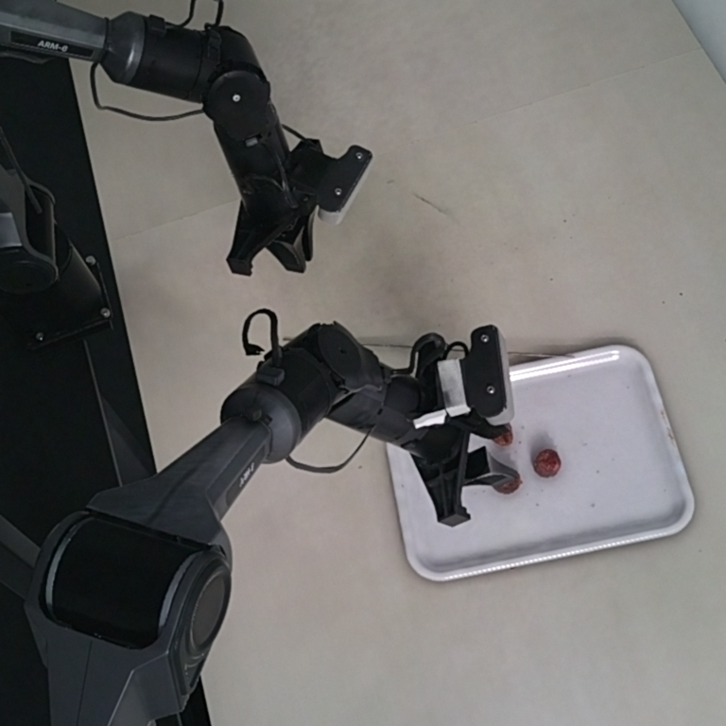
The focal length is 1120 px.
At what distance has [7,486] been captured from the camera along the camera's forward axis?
3.561 ft

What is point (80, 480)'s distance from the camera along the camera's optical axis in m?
1.08

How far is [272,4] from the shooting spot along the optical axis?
1.39 meters

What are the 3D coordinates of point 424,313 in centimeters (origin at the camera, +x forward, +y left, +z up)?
(114.0, -6.3, 5.1)

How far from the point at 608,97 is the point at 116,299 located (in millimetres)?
1174

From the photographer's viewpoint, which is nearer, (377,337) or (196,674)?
(196,674)

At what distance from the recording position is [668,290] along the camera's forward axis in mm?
1111

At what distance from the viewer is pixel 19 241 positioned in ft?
3.31

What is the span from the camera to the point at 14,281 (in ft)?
3.44

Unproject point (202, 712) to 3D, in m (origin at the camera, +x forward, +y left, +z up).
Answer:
(1.462, 0.209, -0.456)

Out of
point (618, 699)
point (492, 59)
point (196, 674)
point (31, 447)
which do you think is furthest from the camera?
point (492, 59)

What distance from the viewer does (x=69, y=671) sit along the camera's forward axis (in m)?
0.60

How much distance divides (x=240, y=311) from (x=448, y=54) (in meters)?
0.40

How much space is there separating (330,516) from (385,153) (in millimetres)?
429

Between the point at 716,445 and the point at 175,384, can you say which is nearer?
the point at 716,445

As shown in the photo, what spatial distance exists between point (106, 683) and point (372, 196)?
2.414 ft

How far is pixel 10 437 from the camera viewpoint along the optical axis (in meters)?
1.11
